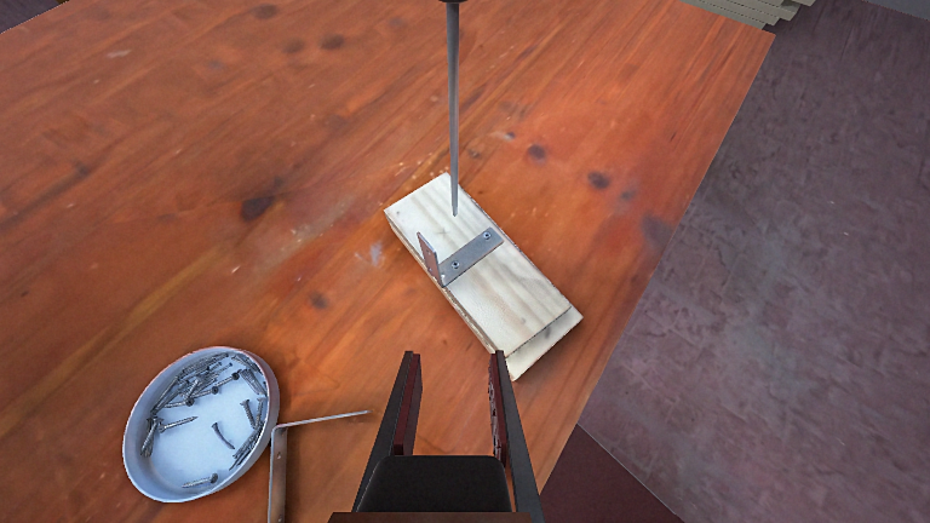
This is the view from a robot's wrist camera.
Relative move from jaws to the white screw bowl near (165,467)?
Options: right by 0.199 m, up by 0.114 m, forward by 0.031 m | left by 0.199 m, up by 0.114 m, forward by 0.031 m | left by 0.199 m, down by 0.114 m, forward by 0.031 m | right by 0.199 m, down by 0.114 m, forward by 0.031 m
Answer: left by 0.199 m, down by 0.114 m, forward by 0.031 m
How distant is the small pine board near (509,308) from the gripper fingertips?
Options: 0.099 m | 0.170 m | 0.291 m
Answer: 0.099 m
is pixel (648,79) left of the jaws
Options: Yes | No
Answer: No
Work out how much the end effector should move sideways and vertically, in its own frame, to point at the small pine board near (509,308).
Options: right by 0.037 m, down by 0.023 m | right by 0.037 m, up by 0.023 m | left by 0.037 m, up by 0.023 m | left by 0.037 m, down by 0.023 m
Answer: right by 0.037 m, down by 0.023 m
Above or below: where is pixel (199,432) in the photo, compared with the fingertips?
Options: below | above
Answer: below
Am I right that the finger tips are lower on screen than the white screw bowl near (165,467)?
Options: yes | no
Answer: no
